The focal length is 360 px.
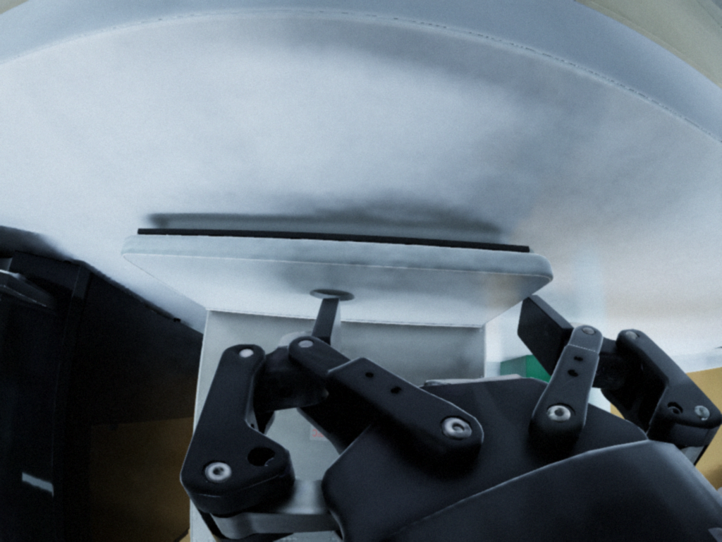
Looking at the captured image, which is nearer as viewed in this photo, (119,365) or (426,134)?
(426,134)

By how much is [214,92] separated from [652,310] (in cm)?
35.5

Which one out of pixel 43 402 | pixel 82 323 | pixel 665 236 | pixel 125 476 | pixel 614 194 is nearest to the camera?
pixel 614 194

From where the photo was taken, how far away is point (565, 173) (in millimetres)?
96

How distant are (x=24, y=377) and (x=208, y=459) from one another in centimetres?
23.6

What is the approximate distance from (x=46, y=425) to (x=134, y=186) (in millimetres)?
200

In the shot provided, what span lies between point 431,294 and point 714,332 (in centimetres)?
57.9

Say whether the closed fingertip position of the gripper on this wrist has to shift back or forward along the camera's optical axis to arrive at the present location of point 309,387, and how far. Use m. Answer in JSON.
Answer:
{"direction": "back", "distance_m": 0.060}

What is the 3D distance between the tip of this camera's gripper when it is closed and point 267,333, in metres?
0.10

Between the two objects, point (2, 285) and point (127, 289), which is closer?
point (2, 285)

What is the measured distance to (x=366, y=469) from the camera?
0.215ft

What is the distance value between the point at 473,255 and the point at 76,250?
0.817 ft

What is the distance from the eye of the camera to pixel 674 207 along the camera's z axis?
101 millimetres

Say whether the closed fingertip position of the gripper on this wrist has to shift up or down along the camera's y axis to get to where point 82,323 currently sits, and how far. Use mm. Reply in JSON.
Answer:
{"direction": "down", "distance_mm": 24}

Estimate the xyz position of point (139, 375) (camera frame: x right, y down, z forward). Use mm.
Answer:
(-223, 105, 302)

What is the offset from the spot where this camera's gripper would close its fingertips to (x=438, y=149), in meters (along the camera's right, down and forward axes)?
(-0.011, -0.050, -0.074)

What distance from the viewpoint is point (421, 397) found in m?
0.08

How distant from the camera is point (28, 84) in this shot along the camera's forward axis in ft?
0.20

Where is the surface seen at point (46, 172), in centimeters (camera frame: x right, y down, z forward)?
(-13.2, -4.1, 10.4)

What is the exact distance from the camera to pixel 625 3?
0.12m

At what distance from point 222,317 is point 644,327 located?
43.0 cm

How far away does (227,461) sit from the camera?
0.206ft

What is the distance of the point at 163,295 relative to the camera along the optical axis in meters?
0.29

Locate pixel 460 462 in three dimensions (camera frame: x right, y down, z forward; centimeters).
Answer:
(2.0, 3.9, 6.3)

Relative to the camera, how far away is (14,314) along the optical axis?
17.4 centimetres

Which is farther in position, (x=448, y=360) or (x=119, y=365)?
(x=119, y=365)

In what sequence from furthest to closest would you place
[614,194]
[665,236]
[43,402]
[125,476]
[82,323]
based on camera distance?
[125,476]
[82,323]
[43,402]
[665,236]
[614,194]
